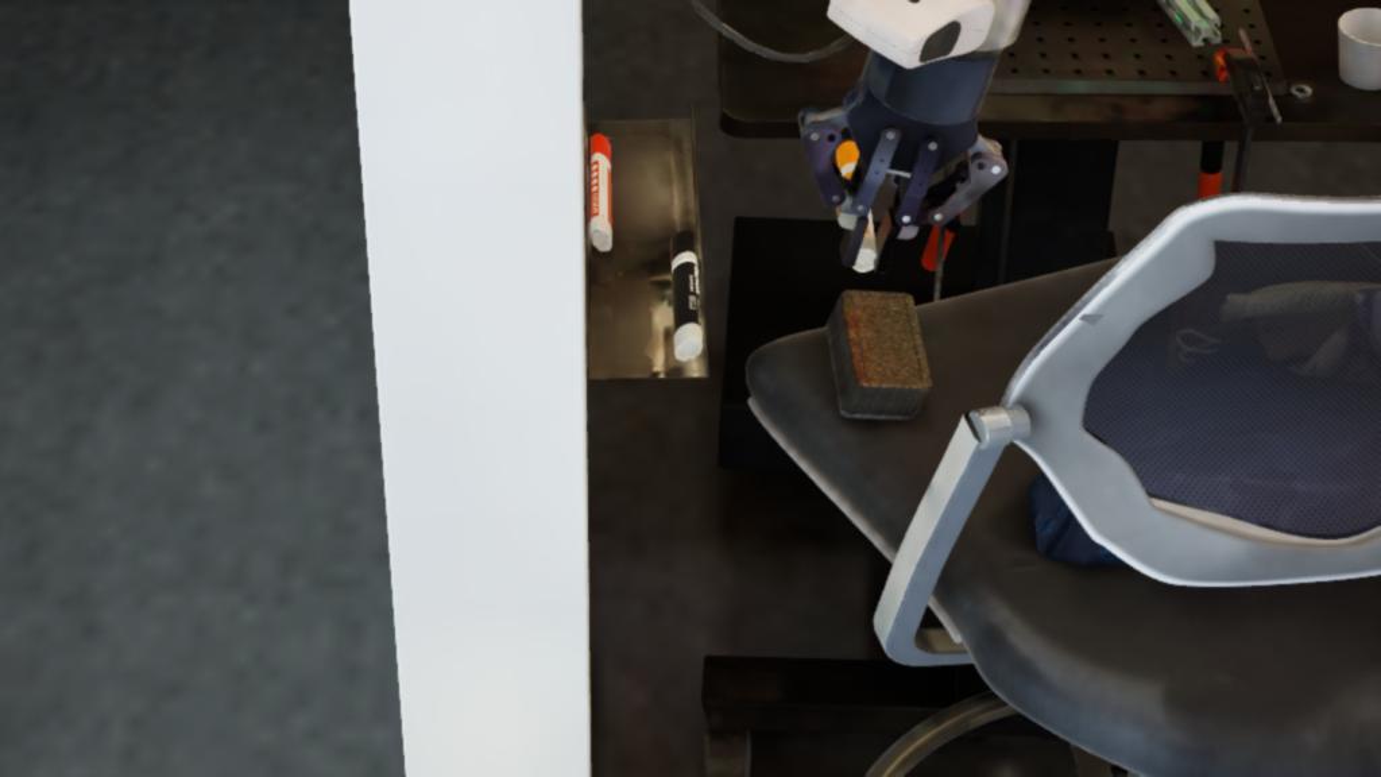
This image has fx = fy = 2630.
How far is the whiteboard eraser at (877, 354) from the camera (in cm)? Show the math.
Real size ≈ 6.6 cm
Edge pixels: (832, 362), (923, 347)
Size in pixels = √((923 − 832)² + (362 − 347)²) = 92 px
Depth = focal length × real size ÷ size in pixels = 2630 × 6.6 ÷ 92 = 188.7 cm
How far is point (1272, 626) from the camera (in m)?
1.680
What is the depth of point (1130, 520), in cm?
149.5
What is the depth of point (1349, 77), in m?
2.105
